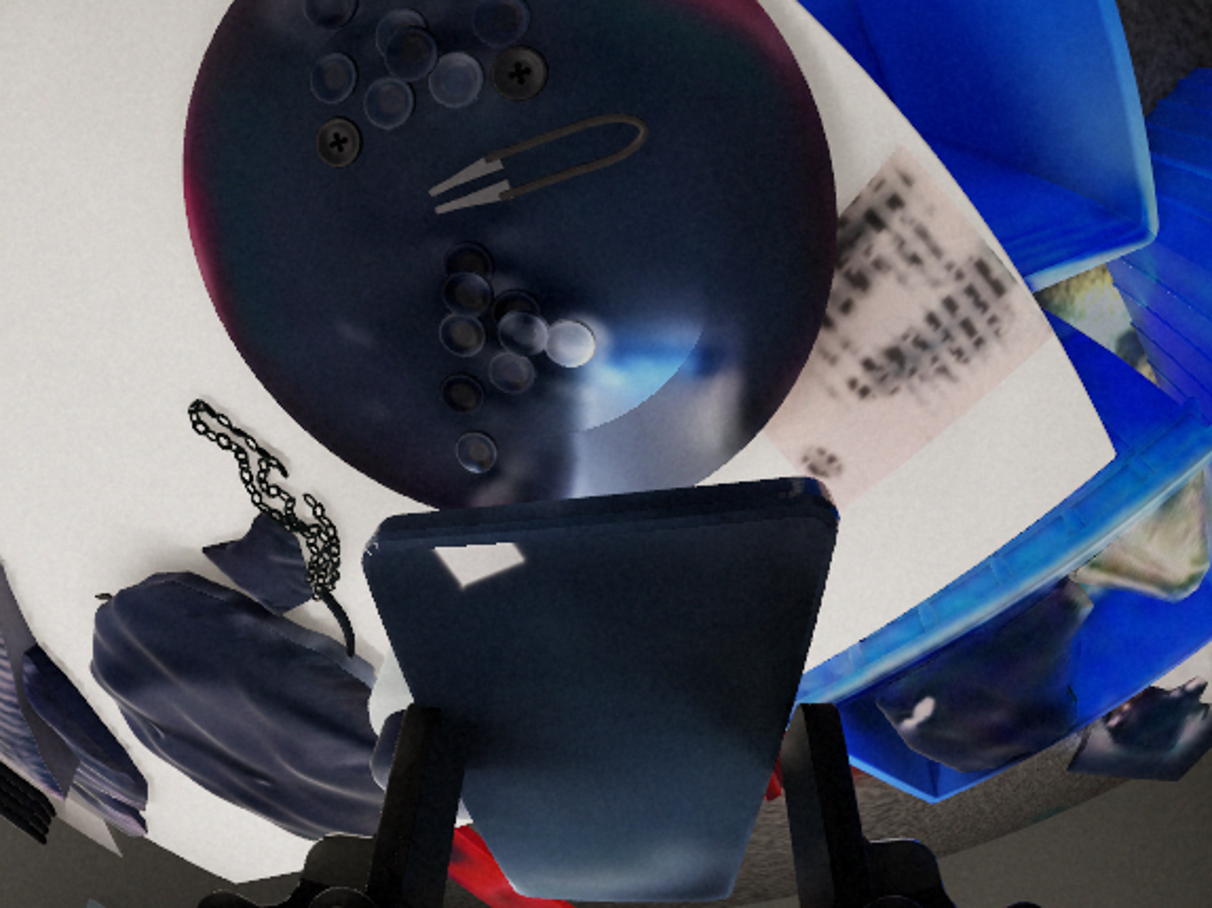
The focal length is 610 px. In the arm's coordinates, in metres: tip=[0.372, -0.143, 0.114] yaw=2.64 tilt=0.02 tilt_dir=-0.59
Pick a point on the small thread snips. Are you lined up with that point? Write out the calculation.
Small thread snips: pixel (490, 161)
Where the gripper would land: (637, 360)
Offset right in the picture: about -0.048 m
Offset up in the picture: about 0.077 m
Picture right, in the arm's axes = (cos(yaw), sin(yaw)) = (cos(2.64), sin(2.64)) = (-0.877, 0.481)
Picture up, in the arm's axes = (-sin(yaw), cos(yaw)) = (-0.481, -0.877)
Move = offset right * picture right + offset up * picture up = -0.048 * (-0.877, 0.481) + 0.077 * (-0.481, -0.877) = (0.005, -0.091) m
Target = tip + move = (0.372, -0.143) + (0.005, -0.091) = (0.377, -0.234) m
Length of the move = sqrt(0.005^2 + (-0.091)^2) = 0.091 m
Lined up (within 0.02 m)? 0.091 >= 0.02, so no
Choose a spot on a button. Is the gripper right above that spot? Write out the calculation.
Button: pixel (509, 24)
Where the gripper would land: (637, 360)
Offset right in the picture: about -0.040 m
Offset up in the picture: about 0.123 m
Picture right, in the arm's axes = (cos(yaw), sin(yaw)) = (cos(2.64), sin(2.64)) = (-0.877, 0.481)
Picture up, in the arm's axes = (-sin(yaw), cos(yaw)) = (-0.481, -0.877)
Move = offset right * picture right + offset up * picture up = -0.040 * (-0.877, 0.481) + 0.123 * (-0.481, -0.877) = (-0.024, -0.127) m
Target = tip + move = (0.372, -0.143) + (-0.024, -0.127) = (0.348, -0.270) m
Length of the move = sqrt((-0.024)^2 + (-0.127)^2) = 0.129 m
Lined up (within 0.02 m)? 0.129 >= 0.02, so no
